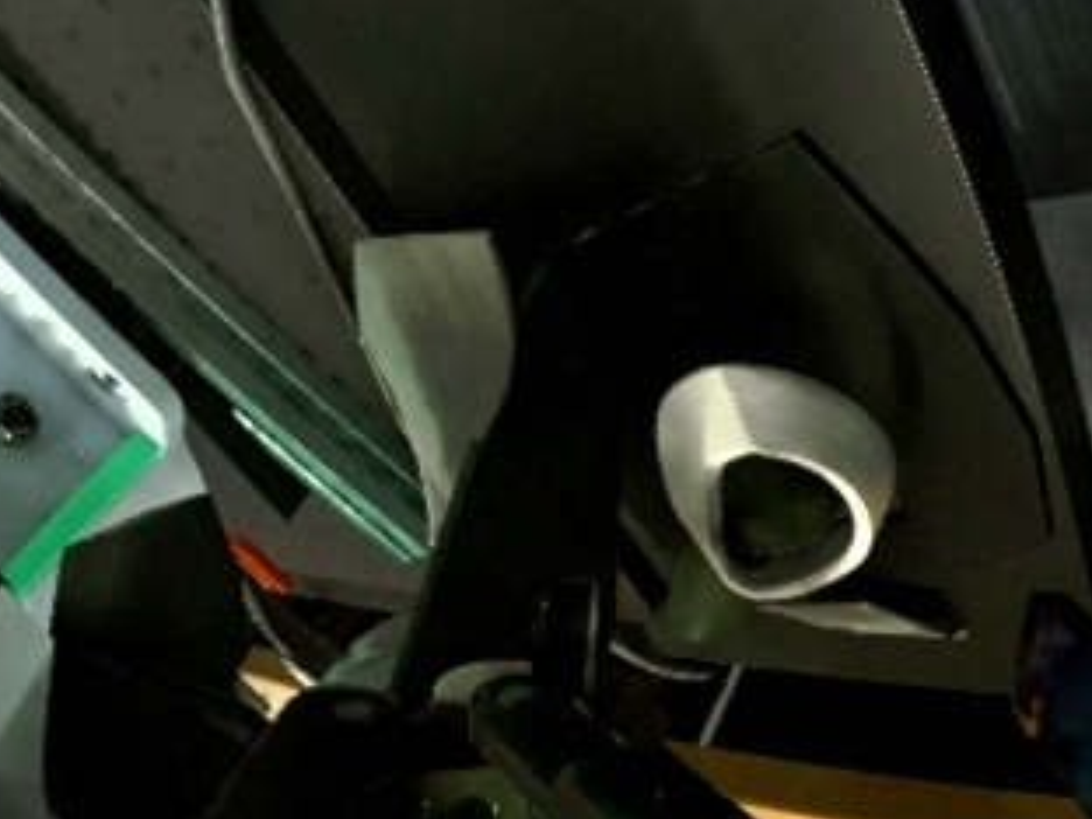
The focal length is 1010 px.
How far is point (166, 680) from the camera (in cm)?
17.0
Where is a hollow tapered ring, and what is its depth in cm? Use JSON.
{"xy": [813, 446], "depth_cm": 19.0}
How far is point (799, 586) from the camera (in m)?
0.252
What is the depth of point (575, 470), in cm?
25.6
